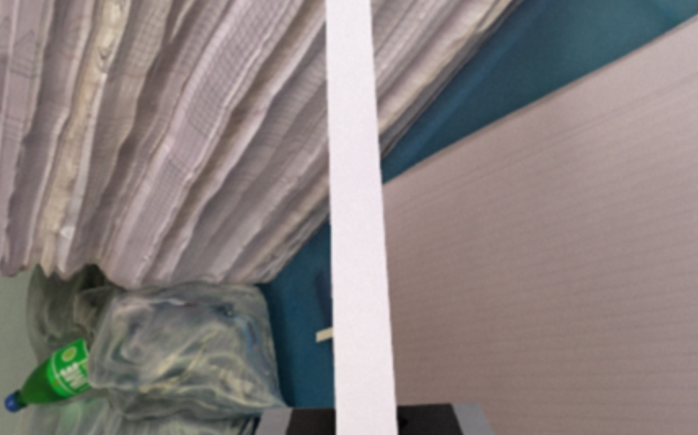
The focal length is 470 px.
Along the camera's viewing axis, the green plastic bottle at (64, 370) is 29.7 inches out.
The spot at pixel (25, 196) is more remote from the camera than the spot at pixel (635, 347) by 8.7 inches.
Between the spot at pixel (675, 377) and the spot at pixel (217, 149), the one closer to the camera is the spot at pixel (675, 377).
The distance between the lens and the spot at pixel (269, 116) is 16.6 inches.
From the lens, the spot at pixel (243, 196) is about 20.2 inches away.
